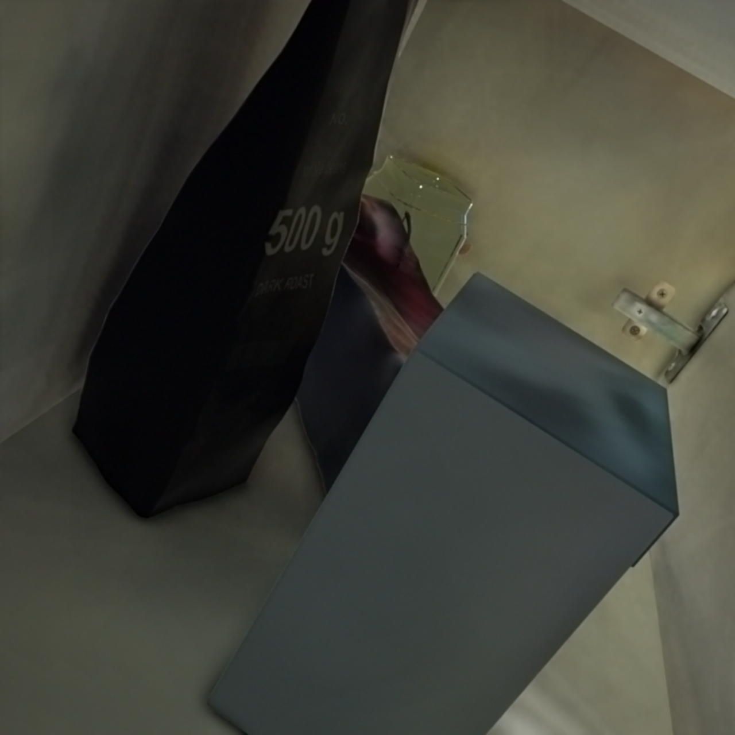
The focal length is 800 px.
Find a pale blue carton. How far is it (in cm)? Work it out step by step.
Pixel: (424, 623)
Edges: (333, 484), (573, 632)
Size in pixels = sqrt((573 - 333)^2 + (632 - 484)^2) = 282 px
Actual size: about 6.6 cm
Distance from the camera = focal length * actual size / size in pixels = 800 * 6.6 / 282 = 18.7 cm
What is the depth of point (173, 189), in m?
0.300
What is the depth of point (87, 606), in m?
0.243
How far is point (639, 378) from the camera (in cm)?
23.2
